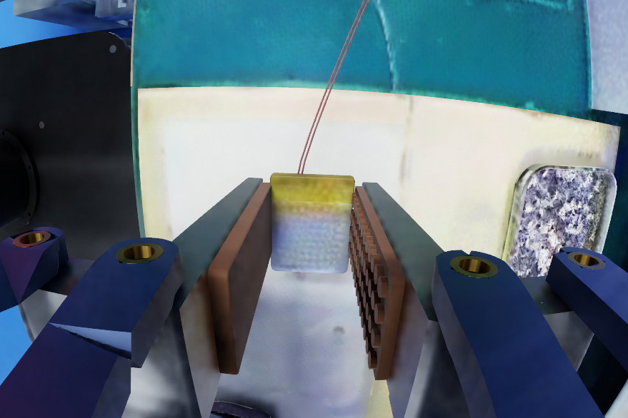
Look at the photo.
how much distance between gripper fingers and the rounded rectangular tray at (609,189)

152 mm

